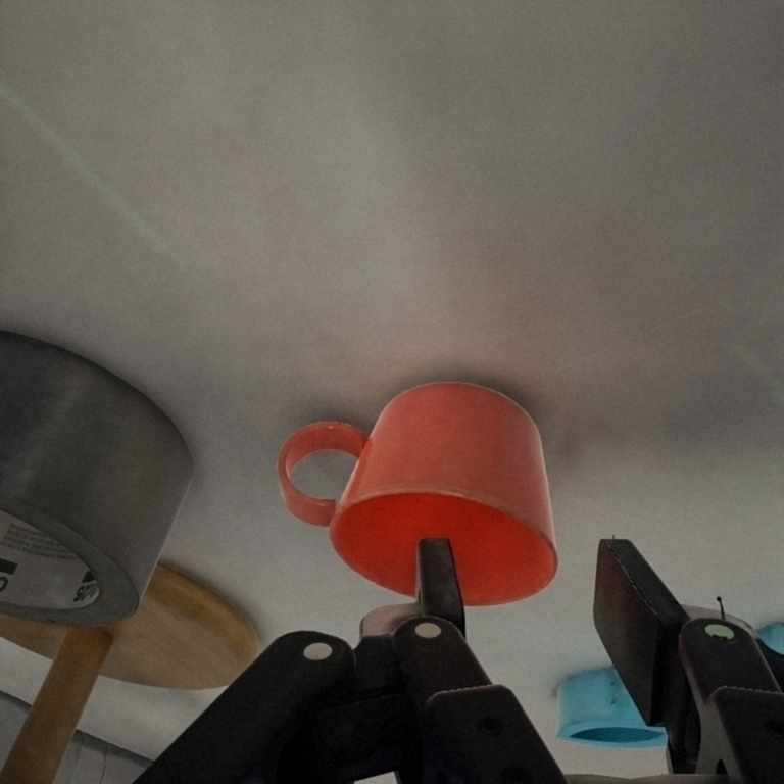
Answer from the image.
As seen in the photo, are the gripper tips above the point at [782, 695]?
yes

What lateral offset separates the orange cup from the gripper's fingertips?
21 mm to the left

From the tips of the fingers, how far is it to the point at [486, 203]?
about 83 mm

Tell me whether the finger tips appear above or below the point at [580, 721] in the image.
above

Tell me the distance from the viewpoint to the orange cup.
about 176 mm

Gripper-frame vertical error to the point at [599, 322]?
56 mm up

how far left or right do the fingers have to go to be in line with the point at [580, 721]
56 mm to the right

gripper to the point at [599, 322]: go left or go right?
right

